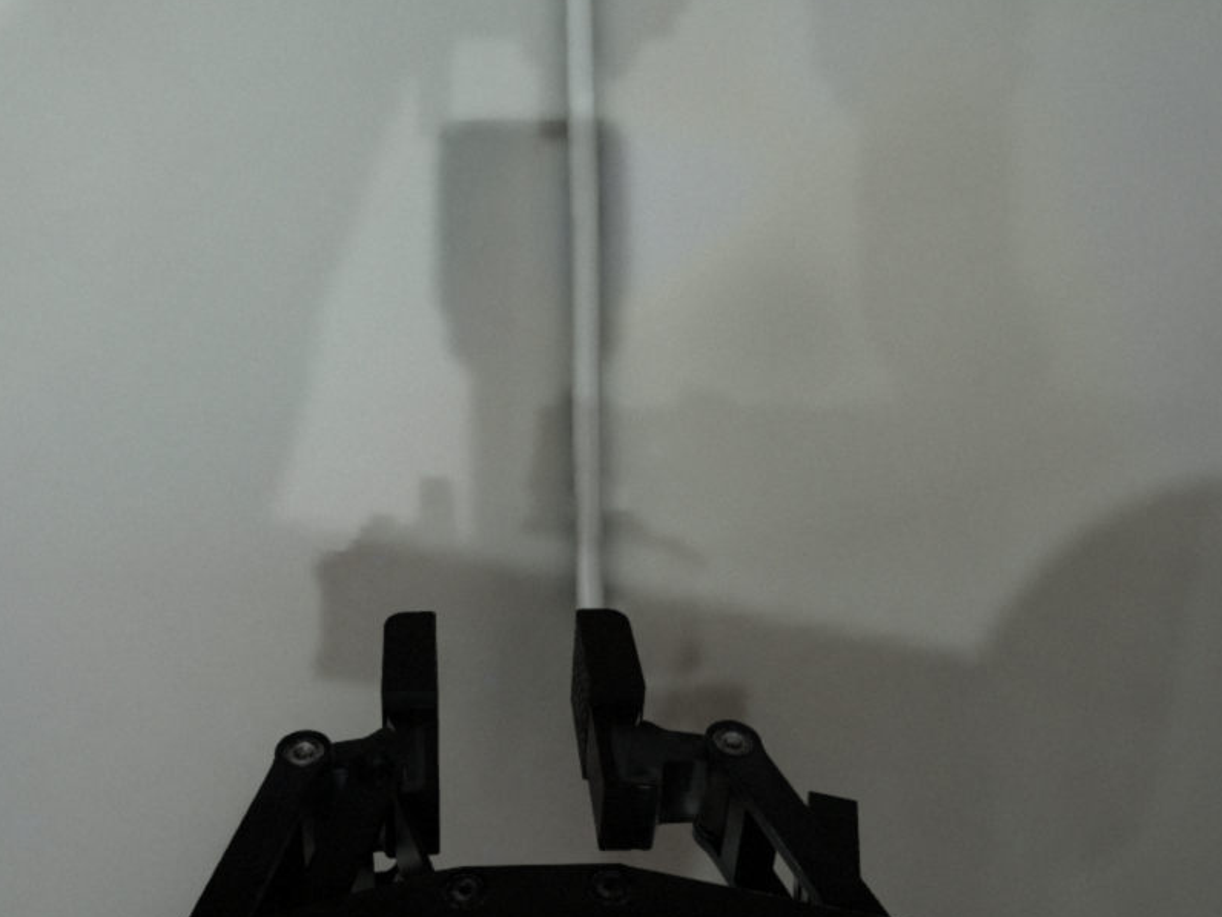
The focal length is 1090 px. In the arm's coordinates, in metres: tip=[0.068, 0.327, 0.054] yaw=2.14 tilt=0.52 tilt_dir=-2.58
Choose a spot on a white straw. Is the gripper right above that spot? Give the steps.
White straw: pixel (584, 65)
Going straight down, the gripper lands at: (474, 587)
Error right in the picture ≈ 0.029 m
Error up in the picture ≈ 0.132 m
Picture right, in the arm's axes = (cos(yaw), sin(yaw)) = (cos(2.14), sin(2.14)) = (-0.539, 0.842)
Picture up, in the arm's axes = (-sin(yaw), cos(yaw)) = (-0.842, -0.539)
Move = error right × picture right + error up × picture up = 0.029 × (-0.539, 0.842) + 0.132 × (-0.842, -0.539) = (-0.127, -0.047) m
Target = tip + move = (0.068, 0.327) + (-0.127, -0.047) = (-0.059, 0.280) m
Length of the move = √((-0.127)² + (-0.047)²) = 0.135 m
Lined up (within 0.02 m)? 0.135 ≥ 0.02, so no
